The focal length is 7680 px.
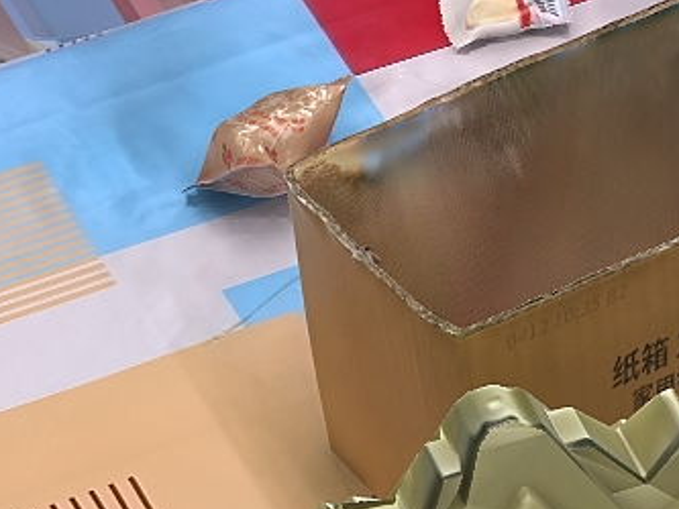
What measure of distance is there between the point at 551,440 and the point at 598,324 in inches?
5.76

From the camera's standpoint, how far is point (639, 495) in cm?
311.5

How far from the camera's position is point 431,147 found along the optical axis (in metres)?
3.332

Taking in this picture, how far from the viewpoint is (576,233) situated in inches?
133.77

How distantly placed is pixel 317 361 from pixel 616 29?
0.195 metres

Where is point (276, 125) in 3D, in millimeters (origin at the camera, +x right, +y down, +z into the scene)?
(-29, -59, 3505)

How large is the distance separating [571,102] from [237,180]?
216mm

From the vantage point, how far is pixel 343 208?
332.3 cm

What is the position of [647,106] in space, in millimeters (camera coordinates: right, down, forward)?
(136, -65, 3382)

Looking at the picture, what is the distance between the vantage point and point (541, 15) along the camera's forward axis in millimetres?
3601

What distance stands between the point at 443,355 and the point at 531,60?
0.185 meters

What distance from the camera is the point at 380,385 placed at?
3.290 m

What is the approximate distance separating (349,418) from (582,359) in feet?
0.498

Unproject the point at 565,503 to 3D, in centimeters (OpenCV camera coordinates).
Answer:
(9.1, 10.1, 309.8)

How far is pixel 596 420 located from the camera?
3131mm

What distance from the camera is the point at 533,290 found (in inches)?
133.90

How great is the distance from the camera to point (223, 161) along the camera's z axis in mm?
3513
